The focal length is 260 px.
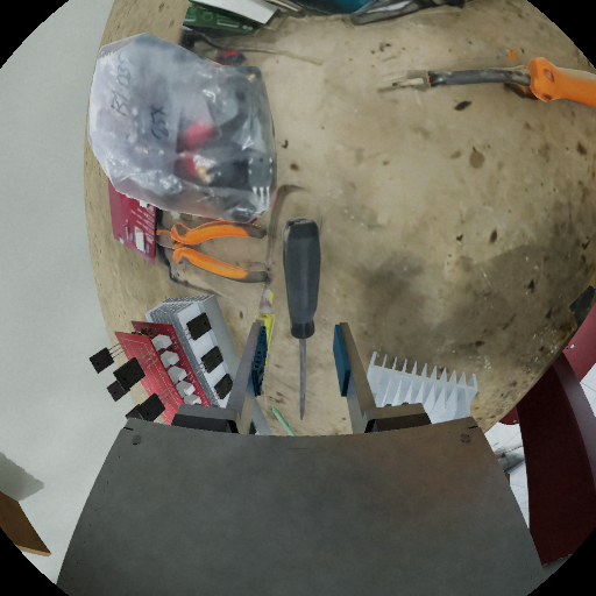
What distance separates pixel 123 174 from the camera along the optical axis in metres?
0.20

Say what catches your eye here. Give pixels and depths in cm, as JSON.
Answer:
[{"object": "orange pliers", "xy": [221, 229], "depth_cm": 22.4}, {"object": "black handled screwdriver", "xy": [298, 300], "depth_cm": 20.6}, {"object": "small black scrap", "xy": [580, 307], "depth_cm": 11.9}, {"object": "red circuit board", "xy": [156, 403], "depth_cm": 21.2}, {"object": "orange soldering iron", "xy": [468, 78], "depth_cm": 9.4}]

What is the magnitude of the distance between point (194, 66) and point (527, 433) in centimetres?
73.7

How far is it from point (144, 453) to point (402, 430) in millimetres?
94

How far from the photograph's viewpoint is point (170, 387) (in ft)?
0.77

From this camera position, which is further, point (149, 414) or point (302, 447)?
point (149, 414)

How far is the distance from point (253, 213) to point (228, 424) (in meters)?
0.16

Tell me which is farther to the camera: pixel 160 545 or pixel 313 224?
pixel 313 224

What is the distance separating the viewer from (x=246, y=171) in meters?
0.18

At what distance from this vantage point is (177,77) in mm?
139

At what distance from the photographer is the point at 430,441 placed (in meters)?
0.07

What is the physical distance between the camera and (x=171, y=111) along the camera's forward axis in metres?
0.15

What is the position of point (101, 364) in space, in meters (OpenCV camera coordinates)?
(-0.227, 0.078, 0.233)

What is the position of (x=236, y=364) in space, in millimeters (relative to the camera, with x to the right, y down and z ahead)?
(-77, 84, 312)

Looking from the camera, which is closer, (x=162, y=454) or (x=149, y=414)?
(x=162, y=454)

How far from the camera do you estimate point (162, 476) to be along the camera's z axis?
63mm

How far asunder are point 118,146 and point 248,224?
161 millimetres

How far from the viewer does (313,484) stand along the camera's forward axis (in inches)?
2.56
